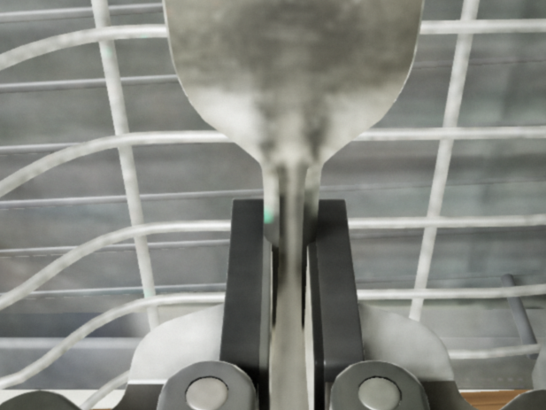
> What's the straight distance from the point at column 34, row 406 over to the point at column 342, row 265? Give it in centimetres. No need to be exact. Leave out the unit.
5
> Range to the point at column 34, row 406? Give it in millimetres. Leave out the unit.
86
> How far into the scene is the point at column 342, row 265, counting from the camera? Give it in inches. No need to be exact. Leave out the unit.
4
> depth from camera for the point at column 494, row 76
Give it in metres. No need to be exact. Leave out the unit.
0.23
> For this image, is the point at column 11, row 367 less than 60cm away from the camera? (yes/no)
yes
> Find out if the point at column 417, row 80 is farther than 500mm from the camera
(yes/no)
no
